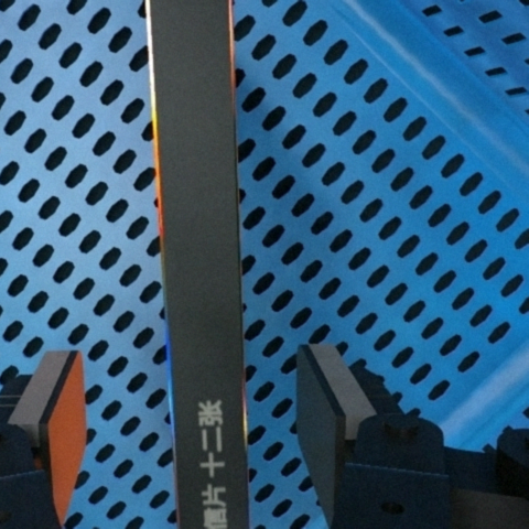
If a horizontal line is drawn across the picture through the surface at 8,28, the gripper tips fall below it.
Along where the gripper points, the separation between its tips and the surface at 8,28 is 2.6 inches.
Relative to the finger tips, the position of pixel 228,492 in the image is lower.
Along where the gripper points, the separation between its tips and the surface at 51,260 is 2.6 inches.
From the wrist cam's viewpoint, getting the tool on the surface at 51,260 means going up.
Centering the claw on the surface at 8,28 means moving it 1.9 inches left and 3.0 inches up.
